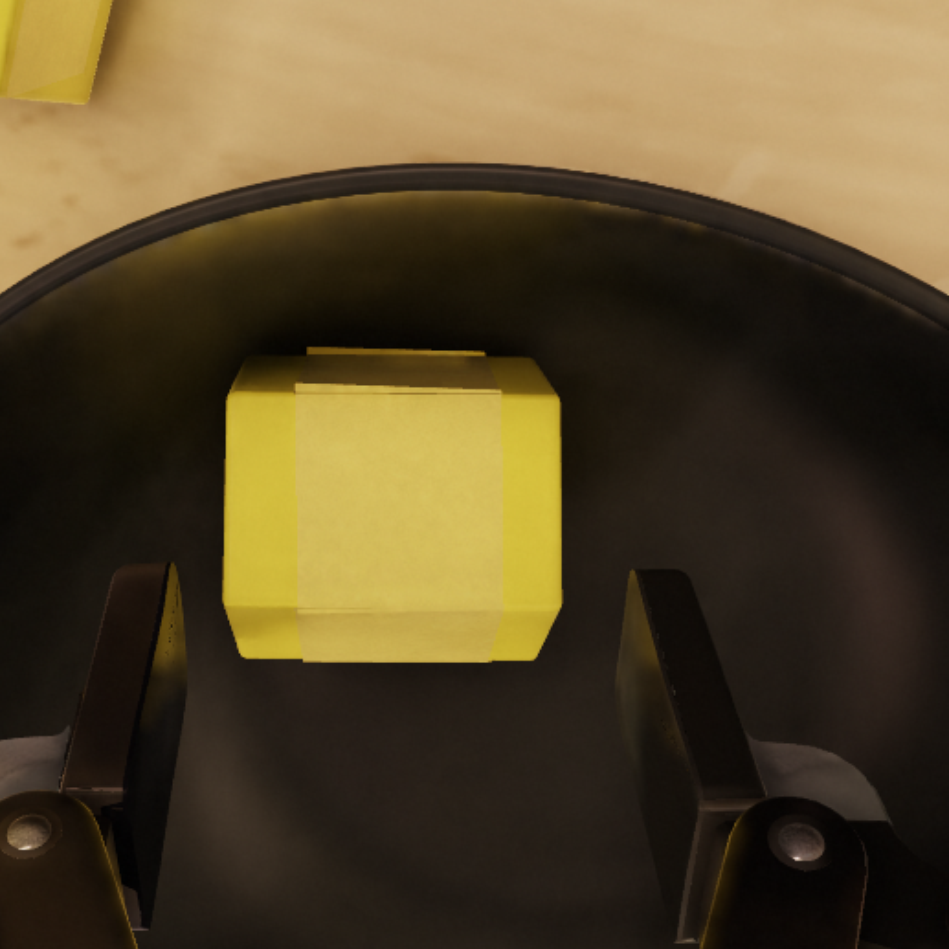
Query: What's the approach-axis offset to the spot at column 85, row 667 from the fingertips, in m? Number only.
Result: 0.023
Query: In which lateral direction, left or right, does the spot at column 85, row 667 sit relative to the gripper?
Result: left
